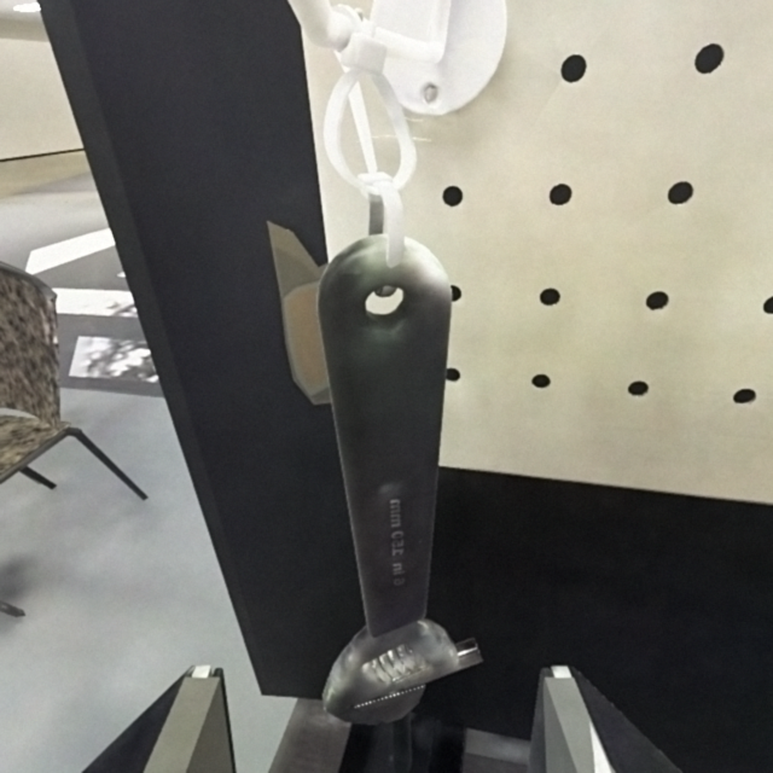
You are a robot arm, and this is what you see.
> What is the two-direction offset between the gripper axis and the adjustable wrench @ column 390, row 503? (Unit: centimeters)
0.2cm to the right, 3.4cm up
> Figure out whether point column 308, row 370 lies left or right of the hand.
left
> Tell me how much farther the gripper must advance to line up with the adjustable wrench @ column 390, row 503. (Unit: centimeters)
~1.9cm
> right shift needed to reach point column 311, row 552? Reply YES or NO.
NO
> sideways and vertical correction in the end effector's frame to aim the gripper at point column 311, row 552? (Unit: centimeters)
4.4cm to the left, 10.0cm down
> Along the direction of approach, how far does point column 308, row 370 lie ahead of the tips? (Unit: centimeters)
~15.5cm
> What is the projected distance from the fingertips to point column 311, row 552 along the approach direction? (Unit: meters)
~0.185m
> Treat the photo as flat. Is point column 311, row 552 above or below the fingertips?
above
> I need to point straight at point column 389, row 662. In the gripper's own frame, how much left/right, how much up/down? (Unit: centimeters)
0.1cm to the right, 2.6cm down
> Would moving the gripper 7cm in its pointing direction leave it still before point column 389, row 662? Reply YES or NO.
NO
